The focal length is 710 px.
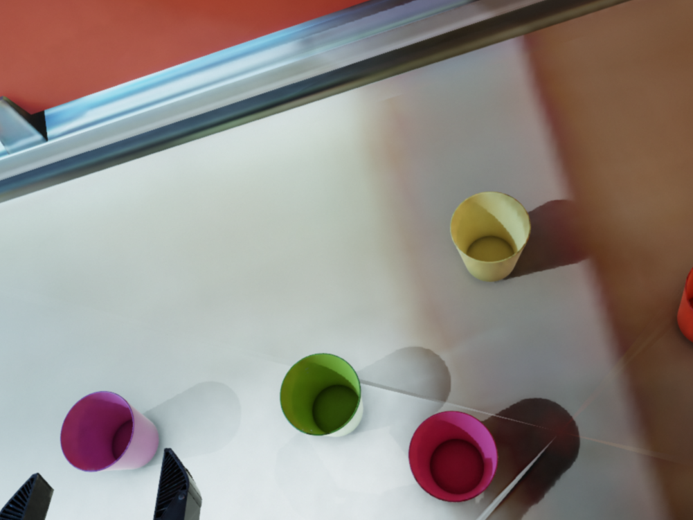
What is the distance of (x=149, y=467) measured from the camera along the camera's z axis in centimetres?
73.1

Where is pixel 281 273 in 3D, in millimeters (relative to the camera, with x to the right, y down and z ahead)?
(-73, 15, 787)

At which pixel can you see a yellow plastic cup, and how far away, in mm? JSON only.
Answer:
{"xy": [480, 229], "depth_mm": 743}

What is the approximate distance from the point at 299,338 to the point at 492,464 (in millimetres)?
245

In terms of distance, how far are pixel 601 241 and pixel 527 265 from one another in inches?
3.10

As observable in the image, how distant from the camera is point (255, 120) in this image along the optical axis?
875 millimetres

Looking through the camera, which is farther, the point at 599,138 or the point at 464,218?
the point at 599,138

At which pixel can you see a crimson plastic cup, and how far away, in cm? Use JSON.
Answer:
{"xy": [449, 471], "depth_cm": 67.1}

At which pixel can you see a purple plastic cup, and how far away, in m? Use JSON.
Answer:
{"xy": [97, 427], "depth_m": 0.723}

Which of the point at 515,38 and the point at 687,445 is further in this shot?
the point at 515,38

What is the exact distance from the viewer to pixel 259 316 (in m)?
0.773

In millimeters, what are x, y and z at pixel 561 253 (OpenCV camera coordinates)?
(223, -6, 736)

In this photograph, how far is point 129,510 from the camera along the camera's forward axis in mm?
717

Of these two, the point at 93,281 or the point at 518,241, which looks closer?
the point at 518,241

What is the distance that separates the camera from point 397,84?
0.856 m

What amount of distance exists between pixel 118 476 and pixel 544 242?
0.507m

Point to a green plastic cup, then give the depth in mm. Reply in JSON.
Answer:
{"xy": [316, 408], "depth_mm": 718}

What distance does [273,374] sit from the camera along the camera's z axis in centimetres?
74.4

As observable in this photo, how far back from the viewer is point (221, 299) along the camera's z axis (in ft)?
2.589

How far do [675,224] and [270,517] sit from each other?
0.503m

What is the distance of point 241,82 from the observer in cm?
84.6
